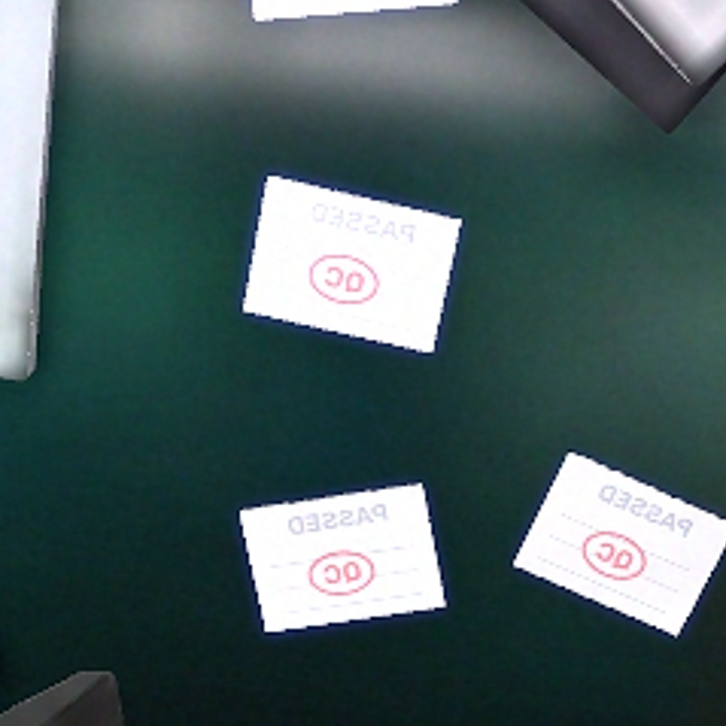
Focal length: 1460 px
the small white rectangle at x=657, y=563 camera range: 14.5 inches
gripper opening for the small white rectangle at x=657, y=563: 1.8 inches
